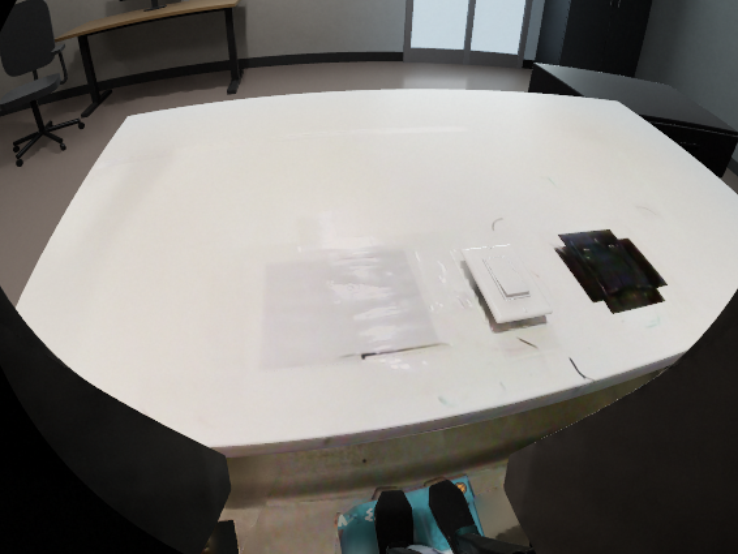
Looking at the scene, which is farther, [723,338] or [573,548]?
[573,548]

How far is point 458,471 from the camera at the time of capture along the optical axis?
104.8cm

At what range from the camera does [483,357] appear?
1.330 ft

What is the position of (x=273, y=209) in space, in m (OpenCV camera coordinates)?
(-0.132, -0.093, 0.574)

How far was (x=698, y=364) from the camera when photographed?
40mm

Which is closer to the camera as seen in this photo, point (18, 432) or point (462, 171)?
point (18, 432)

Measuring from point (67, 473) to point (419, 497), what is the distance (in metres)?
1.10

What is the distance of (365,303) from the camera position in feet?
1.49

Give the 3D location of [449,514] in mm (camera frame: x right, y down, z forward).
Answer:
(190, 561, 896)

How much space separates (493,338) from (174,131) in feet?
2.37

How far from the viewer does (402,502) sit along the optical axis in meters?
0.93

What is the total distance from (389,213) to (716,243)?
56.9 cm

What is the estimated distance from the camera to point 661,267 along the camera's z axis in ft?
1.68

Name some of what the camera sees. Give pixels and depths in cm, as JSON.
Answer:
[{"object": "white switch rocker", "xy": [497, 267], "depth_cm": 45.7}]

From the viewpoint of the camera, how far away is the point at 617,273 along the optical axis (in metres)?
0.50

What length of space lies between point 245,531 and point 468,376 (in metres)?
0.84

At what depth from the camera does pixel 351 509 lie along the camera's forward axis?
3.061 feet

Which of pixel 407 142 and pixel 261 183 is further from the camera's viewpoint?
pixel 407 142
